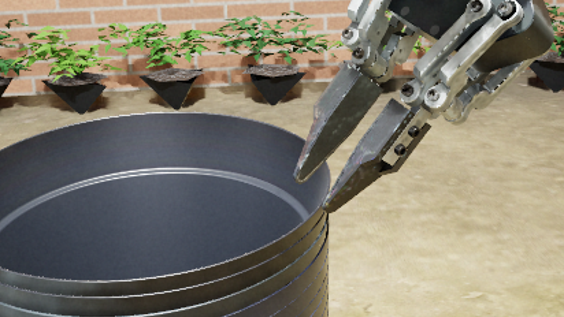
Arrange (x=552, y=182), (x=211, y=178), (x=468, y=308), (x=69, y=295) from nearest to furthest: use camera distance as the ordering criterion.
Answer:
(x=69, y=295) < (x=211, y=178) < (x=468, y=308) < (x=552, y=182)

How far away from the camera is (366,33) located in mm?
377

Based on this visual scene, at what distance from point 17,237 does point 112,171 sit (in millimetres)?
85

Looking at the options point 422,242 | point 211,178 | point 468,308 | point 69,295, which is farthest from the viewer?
point 422,242

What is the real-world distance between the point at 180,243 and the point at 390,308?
2.922 ft

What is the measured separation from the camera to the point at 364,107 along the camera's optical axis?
395mm

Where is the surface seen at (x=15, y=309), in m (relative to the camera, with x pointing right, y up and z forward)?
(-0.130, -0.074, 0.406)

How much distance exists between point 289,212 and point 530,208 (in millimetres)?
1426

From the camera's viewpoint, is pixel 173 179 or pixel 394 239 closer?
pixel 173 179

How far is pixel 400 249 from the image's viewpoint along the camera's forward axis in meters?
1.671

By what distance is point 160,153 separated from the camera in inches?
23.49

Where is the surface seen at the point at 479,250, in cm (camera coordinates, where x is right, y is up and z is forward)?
(39.1, -18.3, 165.1)

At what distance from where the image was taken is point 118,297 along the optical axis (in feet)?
1.284

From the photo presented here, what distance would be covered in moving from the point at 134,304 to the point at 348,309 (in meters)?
1.075

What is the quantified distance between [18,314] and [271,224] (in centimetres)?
20.2

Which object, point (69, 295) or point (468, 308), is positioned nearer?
point (69, 295)

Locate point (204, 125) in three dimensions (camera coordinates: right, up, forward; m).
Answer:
(-0.055, 0.024, 0.588)

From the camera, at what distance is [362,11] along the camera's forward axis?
0.387 meters

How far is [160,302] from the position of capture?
397mm

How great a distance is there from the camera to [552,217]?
1802mm

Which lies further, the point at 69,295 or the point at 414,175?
the point at 414,175

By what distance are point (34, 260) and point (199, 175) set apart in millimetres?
126

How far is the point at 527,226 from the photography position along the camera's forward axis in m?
1.763
